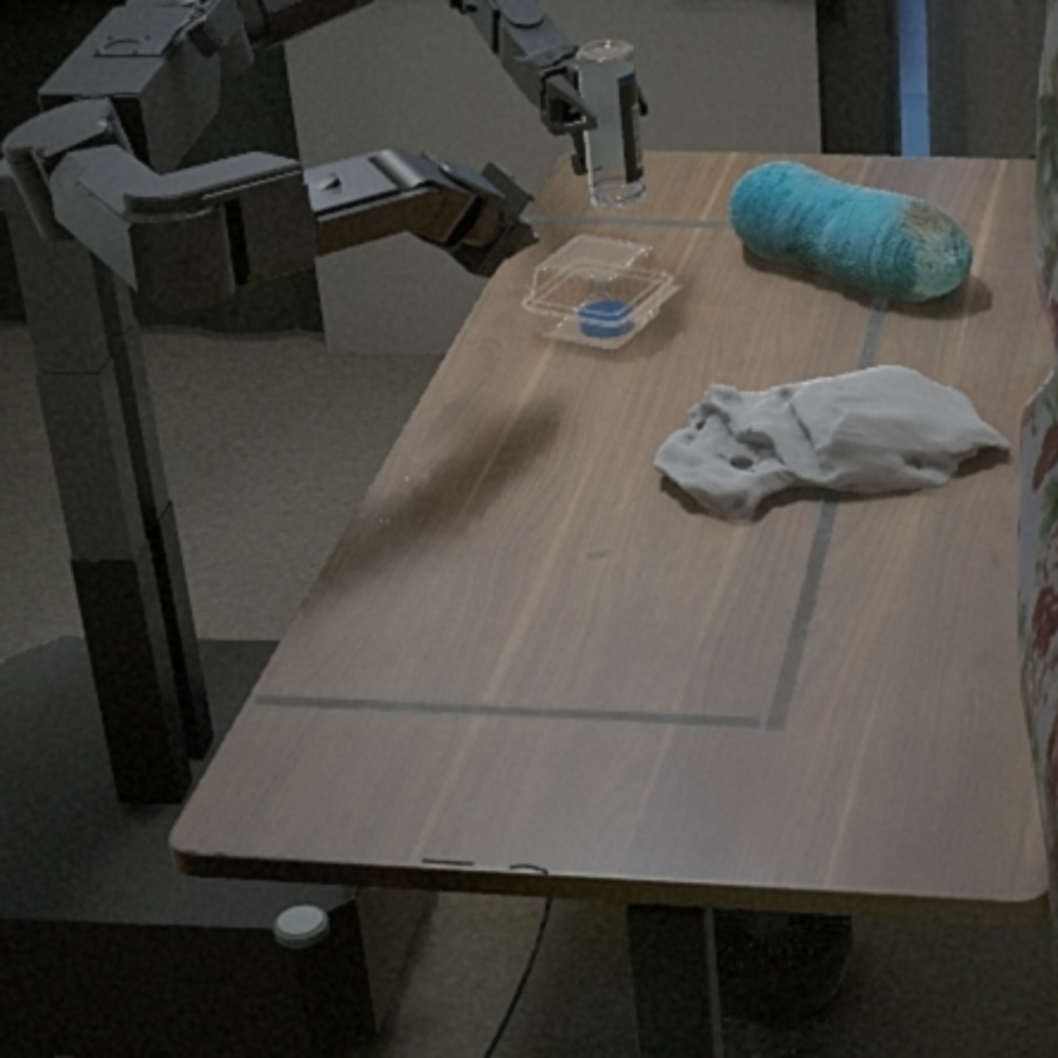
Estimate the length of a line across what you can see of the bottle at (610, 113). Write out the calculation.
Physical span: about 18.7 cm
Edge pixels: (604, 40), (619, 210)
Apparent span = sqrt((619 - 604)^2 + (210 - 40)^2) = 171 px
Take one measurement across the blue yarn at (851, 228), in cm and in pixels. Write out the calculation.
Physical span: about 10.8 cm
Edge pixels: (837, 277), (864, 187)
Apparent span = sqrt((864 - 837)^2 + (277 - 187)^2) = 94 px
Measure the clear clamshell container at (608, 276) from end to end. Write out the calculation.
Physical span: about 15.4 cm
Edge pixels: (543, 334), (652, 247)
Apparent span = sqrt((652 - 543)^2 + (334 - 247)^2) = 139 px
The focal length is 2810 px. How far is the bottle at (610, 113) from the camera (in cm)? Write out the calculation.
Depth = focal length * physical span / apparent span = 2810 * 18.7 / 171 = 307.3 cm
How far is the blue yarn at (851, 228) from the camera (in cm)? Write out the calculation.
Depth = focal length * physical span / apparent span = 2810 * 10.8 / 94 = 322.9 cm
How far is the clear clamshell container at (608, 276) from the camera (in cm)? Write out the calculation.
Depth = focal length * physical span / apparent span = 2810 * 15.4 / 139 = 311.3 cm
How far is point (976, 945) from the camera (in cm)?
354.2
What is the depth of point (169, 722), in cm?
341.1
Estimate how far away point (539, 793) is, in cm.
238.3
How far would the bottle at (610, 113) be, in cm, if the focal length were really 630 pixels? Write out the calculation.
Depth = focal length * physical span / apparent span = 630 * 18.7 / 171 = 68.9 cm
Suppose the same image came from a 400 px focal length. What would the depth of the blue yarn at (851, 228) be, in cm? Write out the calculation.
Depth = focal length * physical span / apparent span = 400 * 10.8 / 94 = 46.0 cm
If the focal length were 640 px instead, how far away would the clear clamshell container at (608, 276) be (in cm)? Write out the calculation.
Depth = focal length * physical span / apparent span = 640 * 15.4 / 139 = 70.9 cm
